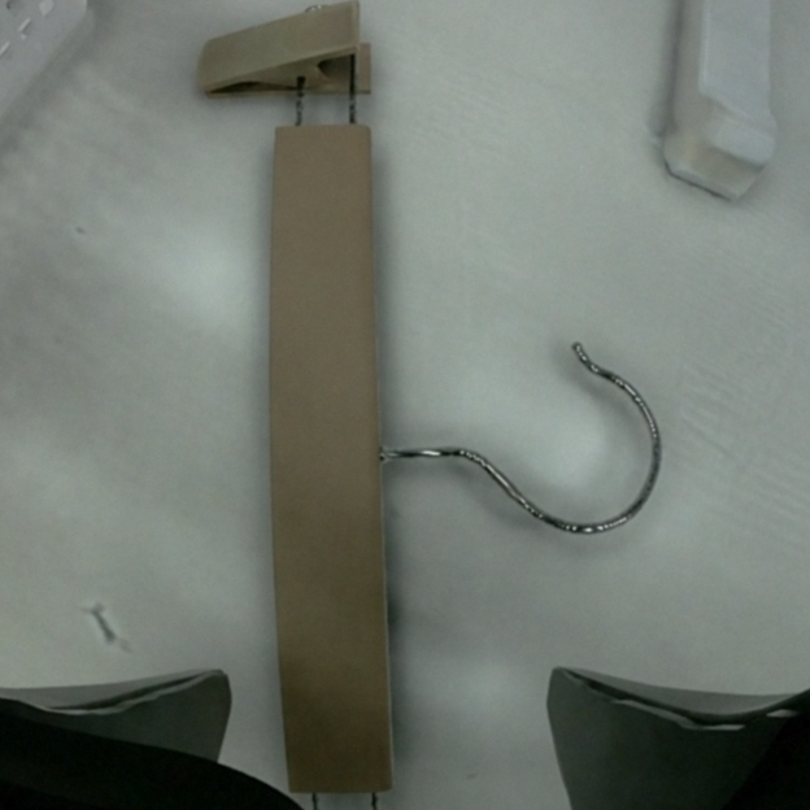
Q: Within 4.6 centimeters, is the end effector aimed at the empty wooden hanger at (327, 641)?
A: yes
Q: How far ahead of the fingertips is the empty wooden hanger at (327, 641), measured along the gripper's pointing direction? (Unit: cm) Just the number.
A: 2.3
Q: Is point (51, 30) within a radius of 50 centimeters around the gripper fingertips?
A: yes
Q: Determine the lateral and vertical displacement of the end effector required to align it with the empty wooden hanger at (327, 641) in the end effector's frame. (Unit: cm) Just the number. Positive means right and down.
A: -1.5, 1.7
